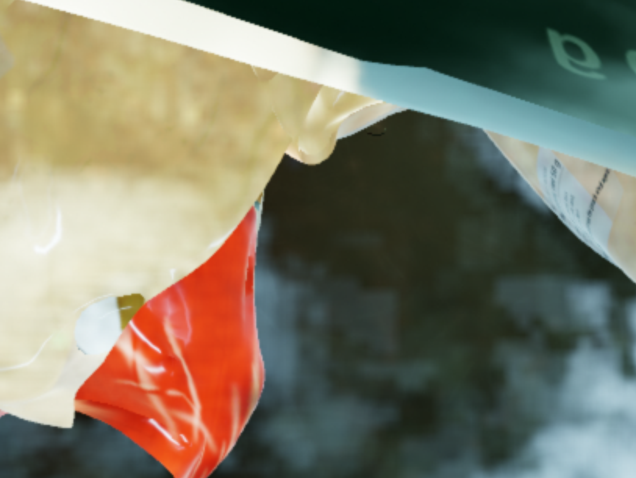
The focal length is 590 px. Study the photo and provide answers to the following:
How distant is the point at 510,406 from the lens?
0.437 feet

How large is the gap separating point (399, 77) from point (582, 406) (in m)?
0.138

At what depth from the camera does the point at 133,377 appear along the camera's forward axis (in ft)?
0.267

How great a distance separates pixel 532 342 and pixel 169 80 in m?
0.115

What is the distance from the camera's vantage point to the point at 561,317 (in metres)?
0.153

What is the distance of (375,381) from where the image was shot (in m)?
0.136

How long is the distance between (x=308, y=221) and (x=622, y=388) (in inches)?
3.89

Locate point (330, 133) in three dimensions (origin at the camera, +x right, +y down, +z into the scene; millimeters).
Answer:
(2, -16, 87)

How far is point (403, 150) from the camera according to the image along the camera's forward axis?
7.71 inches

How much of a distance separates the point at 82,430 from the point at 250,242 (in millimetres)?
58

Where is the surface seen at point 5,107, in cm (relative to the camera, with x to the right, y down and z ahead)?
(-3.9, -1.5, 6.4)

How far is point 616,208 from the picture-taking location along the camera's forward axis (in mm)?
126

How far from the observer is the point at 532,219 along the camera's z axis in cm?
17.9

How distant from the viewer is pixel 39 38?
67 millimetres

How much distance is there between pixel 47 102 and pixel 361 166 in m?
0.129

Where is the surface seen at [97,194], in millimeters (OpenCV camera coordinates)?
(-28, -5, 72)

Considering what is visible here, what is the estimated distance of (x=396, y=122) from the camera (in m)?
0.207
